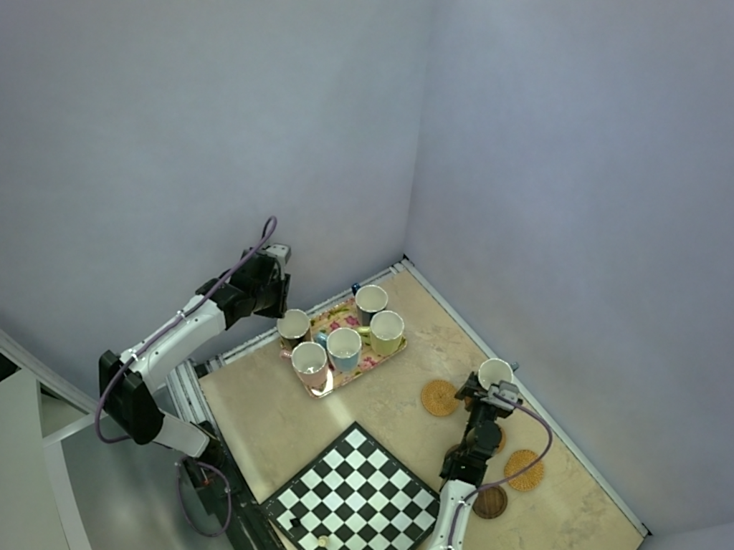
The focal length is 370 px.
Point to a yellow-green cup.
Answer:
[380,329]

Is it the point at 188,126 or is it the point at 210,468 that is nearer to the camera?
the point at 188,126

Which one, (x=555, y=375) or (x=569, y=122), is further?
(x=555, y=375)

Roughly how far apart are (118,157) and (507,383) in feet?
2.641

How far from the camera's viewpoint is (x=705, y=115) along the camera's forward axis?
0.293 metres

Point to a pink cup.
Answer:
(308, 372)

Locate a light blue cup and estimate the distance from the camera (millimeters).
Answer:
(343, 345), 932 millimeters

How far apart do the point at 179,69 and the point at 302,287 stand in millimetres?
670

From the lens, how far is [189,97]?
48.3 centimetres

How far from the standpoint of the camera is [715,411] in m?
0.406

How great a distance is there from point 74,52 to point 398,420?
972 mm

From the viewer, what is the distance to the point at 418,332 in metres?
1.000

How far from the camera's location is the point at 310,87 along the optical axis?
59.9 centimetres

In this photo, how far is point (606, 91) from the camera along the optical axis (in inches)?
16.11

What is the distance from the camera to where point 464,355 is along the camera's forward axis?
0.956m

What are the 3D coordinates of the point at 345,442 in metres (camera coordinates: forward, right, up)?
(0.790, -0.051, -0.390)

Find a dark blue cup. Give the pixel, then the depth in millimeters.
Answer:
[365,304], 1004 millimeters

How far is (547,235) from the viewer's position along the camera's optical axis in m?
0.649

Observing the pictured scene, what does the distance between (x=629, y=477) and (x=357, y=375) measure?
76.7 centimetres

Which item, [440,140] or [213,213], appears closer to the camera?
[213,213]

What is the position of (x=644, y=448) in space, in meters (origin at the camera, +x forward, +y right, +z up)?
(0.583, 0.619, -0.388)
